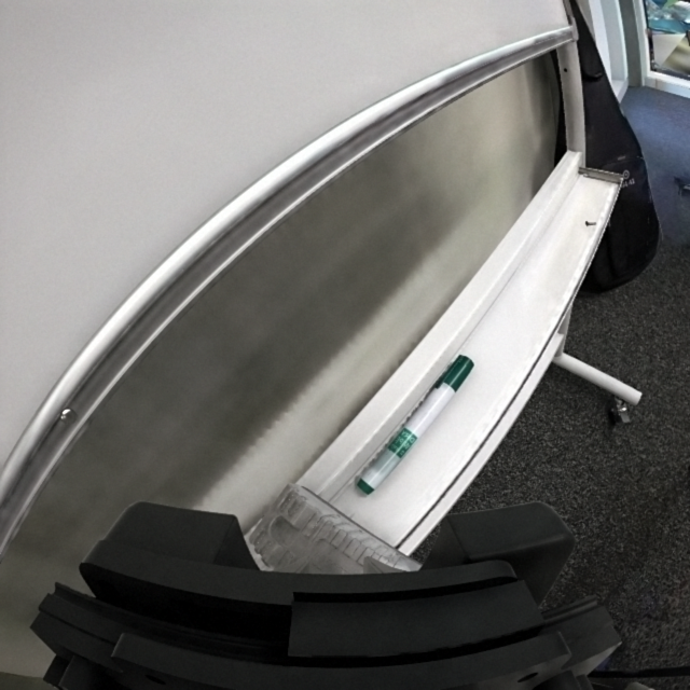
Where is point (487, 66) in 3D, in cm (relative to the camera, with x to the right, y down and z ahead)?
(9.4, -18.4, 15.8)

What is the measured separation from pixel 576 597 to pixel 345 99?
0.982 m

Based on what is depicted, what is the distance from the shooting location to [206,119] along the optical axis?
0.092 m

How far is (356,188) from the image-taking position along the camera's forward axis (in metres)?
0.521

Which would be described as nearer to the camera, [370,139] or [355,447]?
[370,139]

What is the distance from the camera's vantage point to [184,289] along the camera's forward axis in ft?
0.362

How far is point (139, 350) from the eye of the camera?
10.6 cm

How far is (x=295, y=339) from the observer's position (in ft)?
1.880

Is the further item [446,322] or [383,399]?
[446,322]

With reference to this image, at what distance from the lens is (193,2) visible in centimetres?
6.6

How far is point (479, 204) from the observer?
0.779 m

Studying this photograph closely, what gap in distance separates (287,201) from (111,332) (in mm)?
81

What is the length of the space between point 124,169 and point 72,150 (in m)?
0.020

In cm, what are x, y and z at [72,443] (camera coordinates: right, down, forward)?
(-10.5, 3.8, 9.8)

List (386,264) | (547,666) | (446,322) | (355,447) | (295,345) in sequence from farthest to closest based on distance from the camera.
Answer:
(386,264)
(295,345)
(446,322)
(355,447)
(547,666)

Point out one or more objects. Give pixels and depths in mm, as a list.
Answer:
- marker (409, 433): 264 mm

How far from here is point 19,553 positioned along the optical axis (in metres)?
0.320

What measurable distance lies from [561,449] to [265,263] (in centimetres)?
85.1
